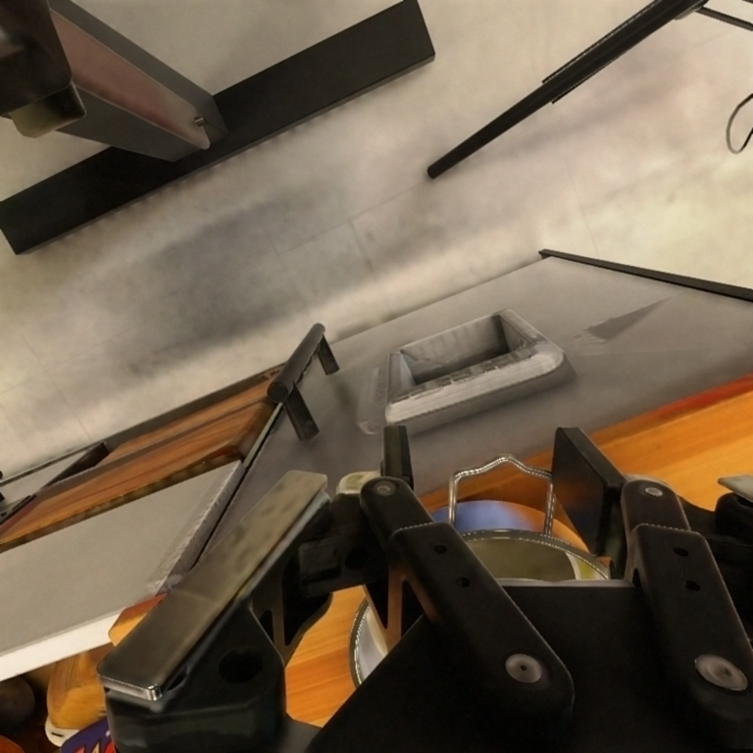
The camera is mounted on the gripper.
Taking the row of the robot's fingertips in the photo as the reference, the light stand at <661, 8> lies above it.
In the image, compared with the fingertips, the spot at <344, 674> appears lower.
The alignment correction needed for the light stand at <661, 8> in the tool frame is 19 cm to the right and 22 cm up.
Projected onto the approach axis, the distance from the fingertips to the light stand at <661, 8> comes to 34 cm.
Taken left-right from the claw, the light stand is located 19 cm to the right.
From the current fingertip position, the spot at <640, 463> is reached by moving 6 cm to the right, 2 cm down and 2 cm forward.
